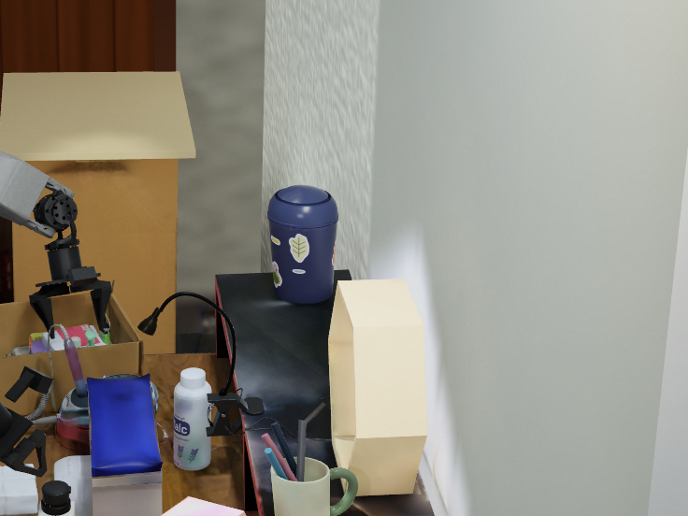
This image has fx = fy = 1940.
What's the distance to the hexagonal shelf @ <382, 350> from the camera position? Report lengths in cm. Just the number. 271
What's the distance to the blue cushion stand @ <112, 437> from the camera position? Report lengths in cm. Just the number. 295
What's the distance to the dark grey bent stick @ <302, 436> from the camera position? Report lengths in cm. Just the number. 272
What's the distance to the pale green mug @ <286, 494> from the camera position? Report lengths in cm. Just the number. 268
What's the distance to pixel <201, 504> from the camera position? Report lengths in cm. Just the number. 262
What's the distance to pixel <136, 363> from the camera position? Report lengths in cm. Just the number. 339
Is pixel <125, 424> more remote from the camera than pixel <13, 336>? No.
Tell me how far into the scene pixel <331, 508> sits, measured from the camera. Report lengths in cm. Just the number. 273
